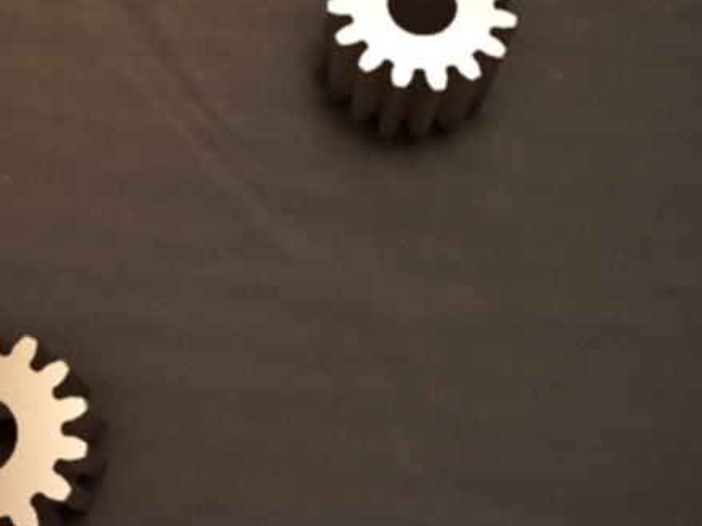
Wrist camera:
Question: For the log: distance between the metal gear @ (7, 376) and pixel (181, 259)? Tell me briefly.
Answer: Measured point to point, the metal gear @ (7, 376) and pixel (181, 259) are 5.1 cm apart.

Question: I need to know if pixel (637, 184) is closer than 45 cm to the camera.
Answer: yes

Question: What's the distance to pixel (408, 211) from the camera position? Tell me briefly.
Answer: From where the picture was taken, pixel (408, 211) is about 23.4 cm away.

